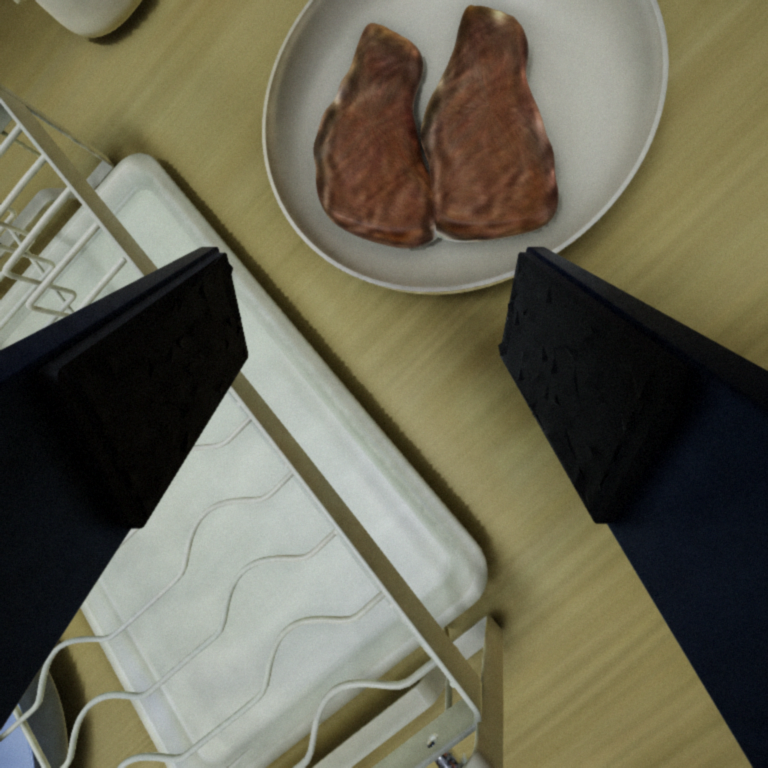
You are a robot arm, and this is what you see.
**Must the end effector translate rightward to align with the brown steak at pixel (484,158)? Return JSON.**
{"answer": true}

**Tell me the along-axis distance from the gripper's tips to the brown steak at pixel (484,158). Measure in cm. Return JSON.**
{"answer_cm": 15.5}

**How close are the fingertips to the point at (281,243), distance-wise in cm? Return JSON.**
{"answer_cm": 19.8}

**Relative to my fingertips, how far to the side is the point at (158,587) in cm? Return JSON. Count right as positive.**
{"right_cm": -14.8}

